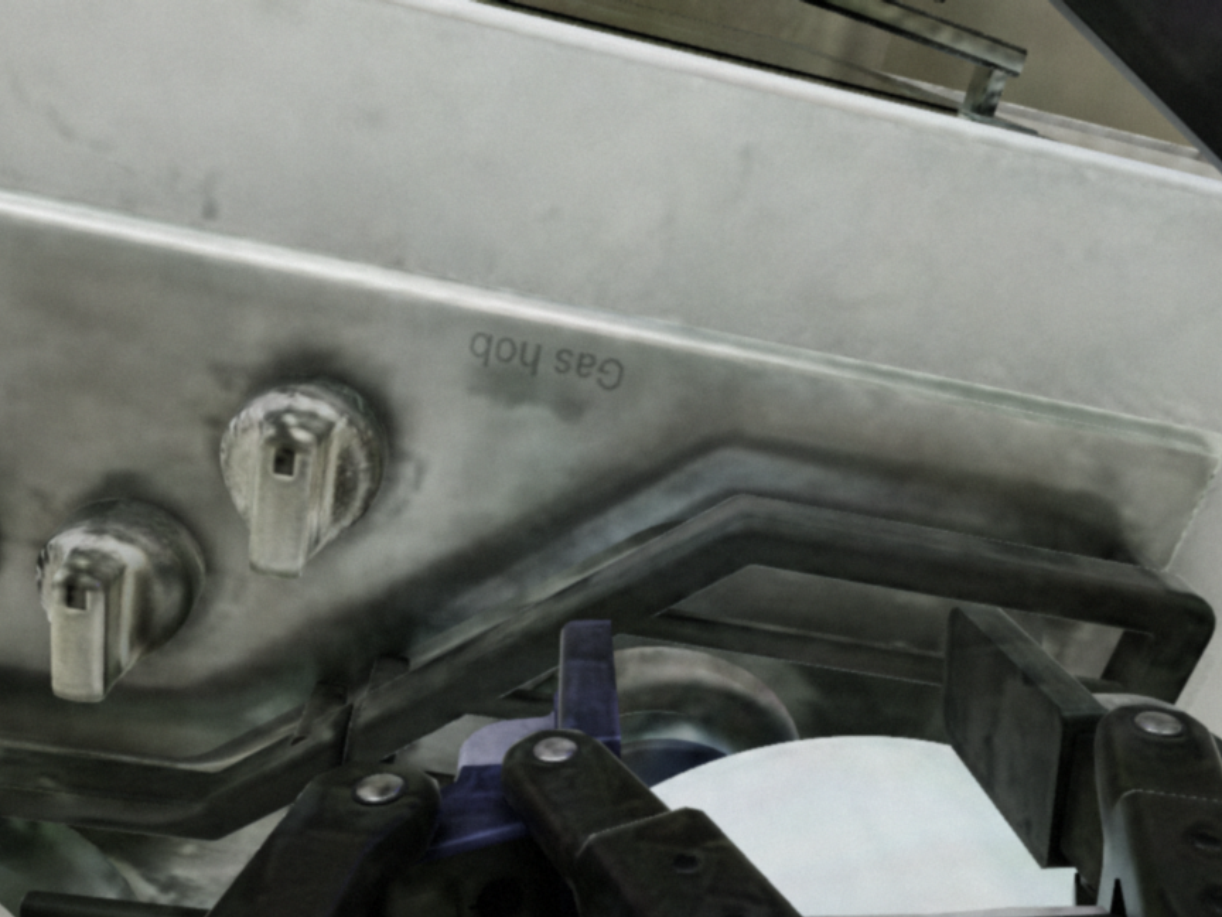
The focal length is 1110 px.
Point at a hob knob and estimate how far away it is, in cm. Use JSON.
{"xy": [309, 480], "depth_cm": 28.0}
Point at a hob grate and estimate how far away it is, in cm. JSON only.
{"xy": [1013, 579], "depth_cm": 31.2}
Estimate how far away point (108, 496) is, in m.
0.327
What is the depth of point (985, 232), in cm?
31.2
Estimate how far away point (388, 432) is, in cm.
32.2
